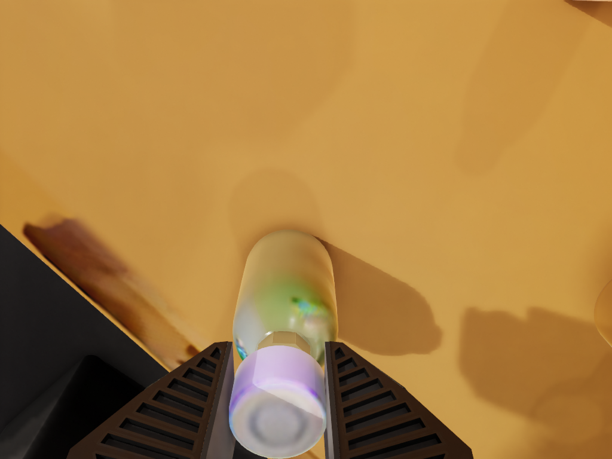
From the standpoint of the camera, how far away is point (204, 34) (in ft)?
0.747

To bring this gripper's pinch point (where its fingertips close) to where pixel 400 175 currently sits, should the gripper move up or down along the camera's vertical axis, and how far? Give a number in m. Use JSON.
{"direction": "up", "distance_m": 0.062}

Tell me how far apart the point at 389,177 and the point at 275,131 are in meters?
0.050

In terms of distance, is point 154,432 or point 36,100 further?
point 36,100

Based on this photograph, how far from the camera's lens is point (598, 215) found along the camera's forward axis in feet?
0.832

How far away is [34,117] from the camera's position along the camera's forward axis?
23.9 centimetres

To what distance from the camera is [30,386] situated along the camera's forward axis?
779mm

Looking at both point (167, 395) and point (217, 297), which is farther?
point (217, 297)

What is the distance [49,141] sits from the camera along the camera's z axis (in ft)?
0.795

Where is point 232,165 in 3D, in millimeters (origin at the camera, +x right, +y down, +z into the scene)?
(-29, -26, 246)

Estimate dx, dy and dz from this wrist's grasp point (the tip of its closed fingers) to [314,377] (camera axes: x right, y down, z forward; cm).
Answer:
(0.8, -0.5, -0.7)

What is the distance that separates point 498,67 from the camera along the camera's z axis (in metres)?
0.232

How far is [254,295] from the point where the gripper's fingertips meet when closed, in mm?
60

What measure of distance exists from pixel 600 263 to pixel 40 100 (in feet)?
0.785

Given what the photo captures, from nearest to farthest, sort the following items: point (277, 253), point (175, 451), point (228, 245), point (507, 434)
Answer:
point (175, 451), point (277, 253), point (228, 245), point (507, 434)

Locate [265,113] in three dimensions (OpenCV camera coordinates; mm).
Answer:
(-16, -45, 238)

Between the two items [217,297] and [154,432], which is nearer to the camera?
[154,432]

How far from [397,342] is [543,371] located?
7.0 centimetres

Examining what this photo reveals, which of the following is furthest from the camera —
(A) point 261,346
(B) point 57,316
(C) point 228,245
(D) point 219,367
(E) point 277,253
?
(B) point 57,316

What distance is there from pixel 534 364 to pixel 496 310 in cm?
3.4

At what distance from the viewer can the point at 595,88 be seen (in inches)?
9.24

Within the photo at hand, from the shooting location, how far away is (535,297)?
0.267 m

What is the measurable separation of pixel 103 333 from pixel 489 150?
0.622 metres

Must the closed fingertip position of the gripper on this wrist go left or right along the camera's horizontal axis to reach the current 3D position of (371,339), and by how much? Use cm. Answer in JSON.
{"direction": "right", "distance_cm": 3.6}

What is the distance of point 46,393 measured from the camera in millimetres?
764

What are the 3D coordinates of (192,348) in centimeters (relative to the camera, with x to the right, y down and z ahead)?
(-5.1, 5.4, 27.7)

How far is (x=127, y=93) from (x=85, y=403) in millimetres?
551
